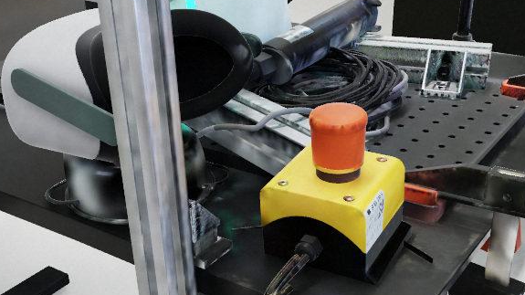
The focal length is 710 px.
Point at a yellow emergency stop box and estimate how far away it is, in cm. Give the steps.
Location: (304, 205)
Opposite edges: (319, 269), (365, 111)
Span in the image = √((365 − 319)² + (269 − 111)²) = 165 px
Real span ≈ 11.0 cm
Distance from the camera = focal length × real span / span in the image = 710 × 11.0 / 165 = 47.3 cm
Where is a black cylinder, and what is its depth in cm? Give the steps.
Location: (353, 22)
Opposite edges: (303, 22), (322, 57)
Span in the image = √((322 − 303)² + (57 − 22)²) = 40 px
Real span ≈ 4.2 cm
Distance from the camera = focal length × real span / span in the image = 710 × 4.2 / 40 = 74.5 cm
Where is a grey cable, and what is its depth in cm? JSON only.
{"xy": [259, 124], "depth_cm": 55.7}
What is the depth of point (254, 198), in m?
0.575
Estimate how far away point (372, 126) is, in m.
0.657
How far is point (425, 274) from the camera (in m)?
0.475
